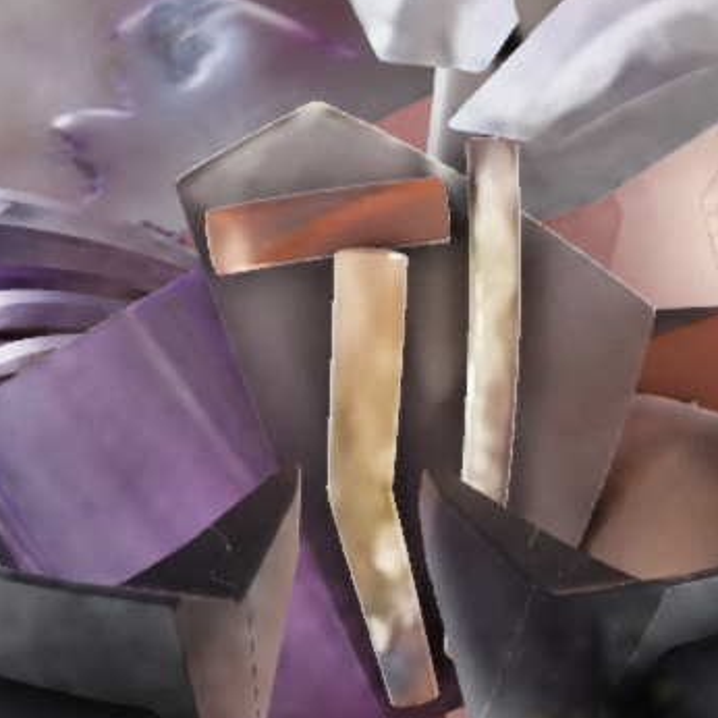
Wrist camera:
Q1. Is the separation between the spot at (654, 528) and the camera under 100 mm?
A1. No

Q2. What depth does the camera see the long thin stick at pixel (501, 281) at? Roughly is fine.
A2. 13 cm.

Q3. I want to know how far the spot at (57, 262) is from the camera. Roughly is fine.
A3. 32 cm from the camera.

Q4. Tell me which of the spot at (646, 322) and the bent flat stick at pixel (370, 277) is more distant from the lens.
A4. I think the spot at (646, 322).

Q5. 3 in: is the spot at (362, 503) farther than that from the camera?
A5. Yes

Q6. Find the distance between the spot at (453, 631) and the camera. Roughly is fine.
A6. Estimated at 8 cm.

